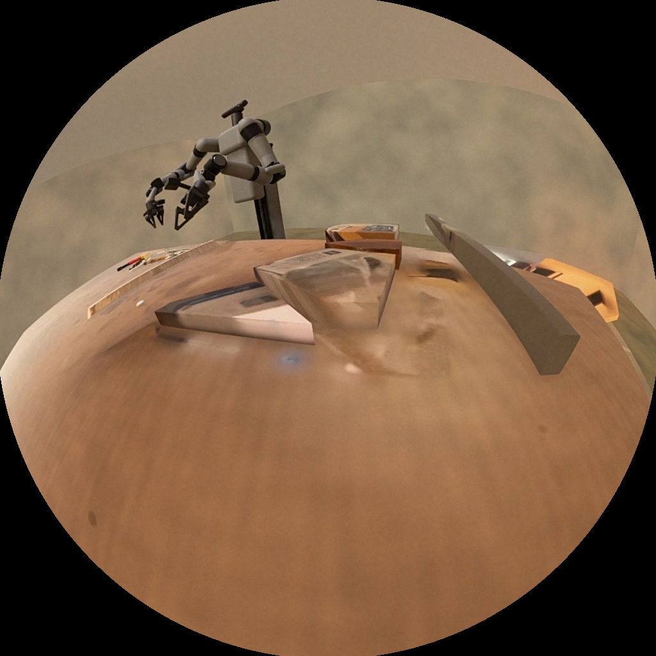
Depth check: is the spot at column 250, row 155 in front of the cream moulding strip @ column 119, row 293 from the camera's point of view? Reply YES or NO.
NO
checking depth order, the spot at column 368, row 270 or the flat box @ column 269, row 318 nearer the camera? Use a full sentence.
Checking the spot at column 368, row 270 against the flat box @ column 269, row 318, the one with less depth is the flat box @ column 269, row 318.
How much farther from the viewer is the spot at column 239, row 119 than the spot at column 289, row 318 (meters)? Use a full sentence.
The difference in camera distance, the spot at column 239, row 119 minus the spot at column 289, row 318, is 0.524 m.
Give the depth of the long grey-brown bar @ column 542, row 320 relative to the camera. [meters] Use a full sentence.
From where the picture was taken, the long grey-brown bar @ column 542, row 320 is about 0.136 m away.
I'd like the distance from the camera to the spot at column 489, row 282. [meters] Use a full sentence.
In this image, the depth of the spot at column 489, row 282 is roughly 0.243 m.
How much distance lies between the spot at column 476, row 278 and the cream moulding strip @ column 119, row 293, point to point (meters)? Use a full sentence.
The straight-line distance between the spot at column 476, row 278 and the cream moulding strip @ column 119, row 293 is 0.787 m.
Kindly provide the distance between the spot at column 289, row 318 and the long grey-brown bar @ column 542, row 320. [meters] Use a full sentence.
The estimated distance from the long grey-brown bar @ column 542, row 320 to the spot at column 289, row 318 is 0.229 m.
